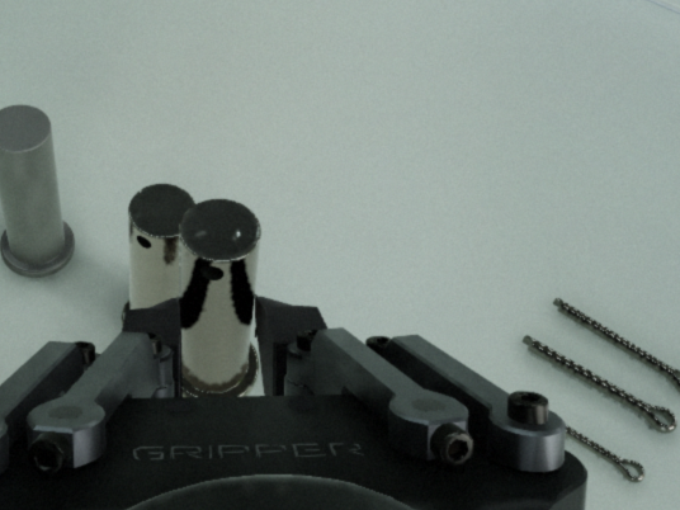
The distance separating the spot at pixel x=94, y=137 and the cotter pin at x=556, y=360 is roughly 188 millimeters.
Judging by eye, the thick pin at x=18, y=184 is 254 millimeters from the camera.
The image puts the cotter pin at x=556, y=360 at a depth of 311 millimeters.
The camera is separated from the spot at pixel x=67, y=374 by 144 millimeters.
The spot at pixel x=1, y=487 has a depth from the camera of 112 millimeters.
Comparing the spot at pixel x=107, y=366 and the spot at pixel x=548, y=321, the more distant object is the spot at pixel x=548, y=321.
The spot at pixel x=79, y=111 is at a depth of 339 millimeters.
